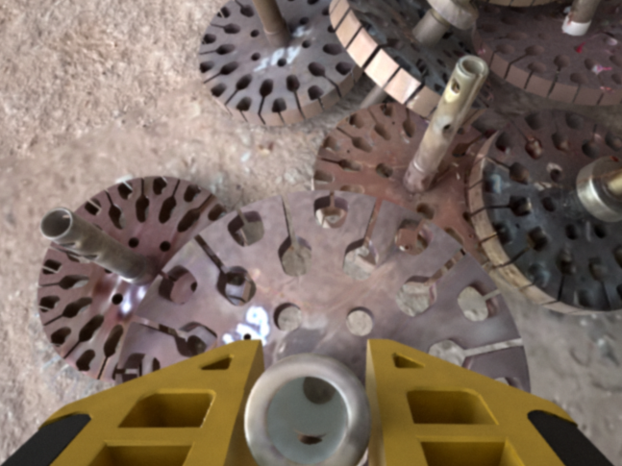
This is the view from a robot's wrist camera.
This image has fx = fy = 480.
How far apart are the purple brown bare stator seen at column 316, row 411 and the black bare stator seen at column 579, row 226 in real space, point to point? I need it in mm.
approx. 245 mm

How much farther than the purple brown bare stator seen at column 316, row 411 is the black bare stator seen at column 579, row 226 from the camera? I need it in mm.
approx. 172 mm

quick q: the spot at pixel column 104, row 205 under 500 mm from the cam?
yes

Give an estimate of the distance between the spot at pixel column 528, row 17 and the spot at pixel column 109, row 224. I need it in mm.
approx. 343 mm

